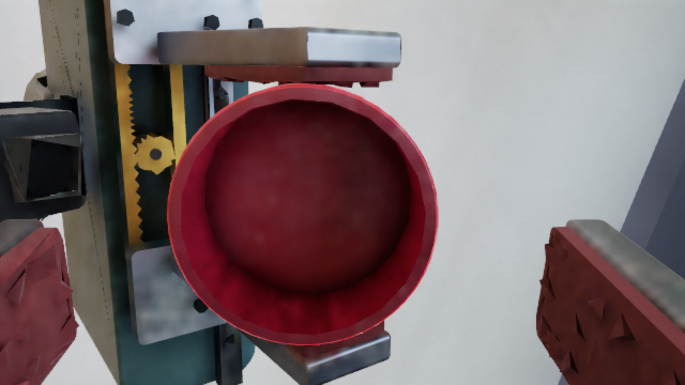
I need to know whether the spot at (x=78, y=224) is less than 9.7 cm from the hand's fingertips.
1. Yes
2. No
2.
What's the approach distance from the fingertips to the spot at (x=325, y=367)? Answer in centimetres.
0.8 cm.
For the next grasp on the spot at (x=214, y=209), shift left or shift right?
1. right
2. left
2.
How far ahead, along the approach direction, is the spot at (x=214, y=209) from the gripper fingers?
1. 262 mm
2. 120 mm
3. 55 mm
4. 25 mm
4.
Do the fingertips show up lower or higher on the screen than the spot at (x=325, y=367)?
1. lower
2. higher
2.
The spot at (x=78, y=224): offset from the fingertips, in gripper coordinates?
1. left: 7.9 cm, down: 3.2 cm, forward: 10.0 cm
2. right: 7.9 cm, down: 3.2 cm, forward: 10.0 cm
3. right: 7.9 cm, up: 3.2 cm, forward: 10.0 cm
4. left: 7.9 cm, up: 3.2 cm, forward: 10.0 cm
1.
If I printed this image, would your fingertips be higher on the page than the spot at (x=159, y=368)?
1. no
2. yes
2.
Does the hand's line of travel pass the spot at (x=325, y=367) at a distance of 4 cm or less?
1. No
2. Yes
2.
